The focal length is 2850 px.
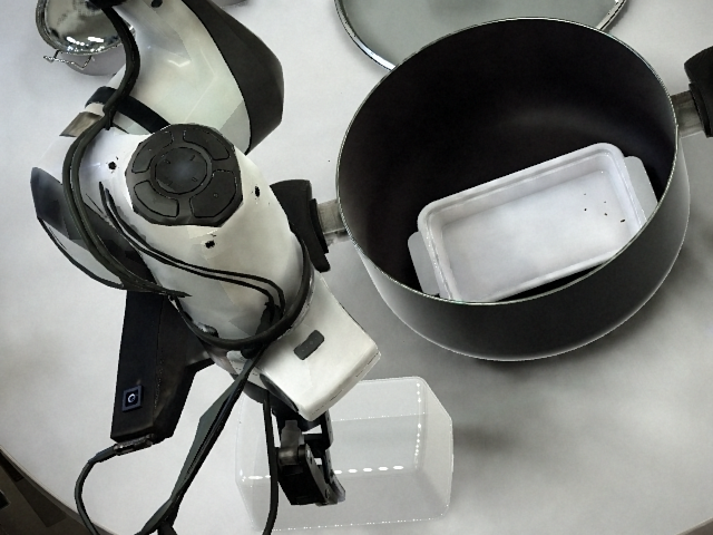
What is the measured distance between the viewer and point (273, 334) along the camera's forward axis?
1771mm

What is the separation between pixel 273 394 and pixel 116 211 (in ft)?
0.551

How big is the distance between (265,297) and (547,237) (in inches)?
14.76

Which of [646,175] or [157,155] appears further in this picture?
[646,175]

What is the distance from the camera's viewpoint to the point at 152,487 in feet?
6.746

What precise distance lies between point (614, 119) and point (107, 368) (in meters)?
0.419

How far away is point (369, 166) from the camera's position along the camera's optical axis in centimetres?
209.0

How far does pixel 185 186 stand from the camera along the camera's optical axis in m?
1.698

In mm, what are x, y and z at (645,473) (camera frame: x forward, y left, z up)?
(1963, -199, -141)

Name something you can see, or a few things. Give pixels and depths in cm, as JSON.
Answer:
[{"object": "small short pot", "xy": [84, 60], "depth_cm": 225.9}]

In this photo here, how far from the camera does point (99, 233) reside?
5.763ft

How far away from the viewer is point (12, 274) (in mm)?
2190

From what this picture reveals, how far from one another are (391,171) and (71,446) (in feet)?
1.022

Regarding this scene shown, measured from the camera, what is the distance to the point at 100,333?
84.26 inches

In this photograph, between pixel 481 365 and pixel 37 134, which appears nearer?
pixel 481 365

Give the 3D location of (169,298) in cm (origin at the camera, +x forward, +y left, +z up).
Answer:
(180.3, 11.8, -1.9)

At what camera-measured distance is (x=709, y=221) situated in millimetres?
2060

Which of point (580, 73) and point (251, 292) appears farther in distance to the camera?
point (580, 73)
